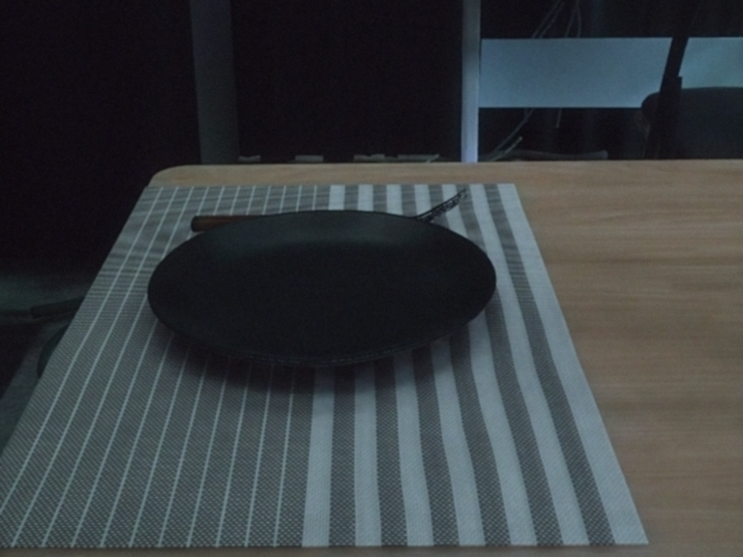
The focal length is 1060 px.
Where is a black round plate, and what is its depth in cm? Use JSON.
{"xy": [405, 300], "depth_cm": 65.0}
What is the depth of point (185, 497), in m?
0.493
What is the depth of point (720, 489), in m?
0.497
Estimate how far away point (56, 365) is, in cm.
60.6
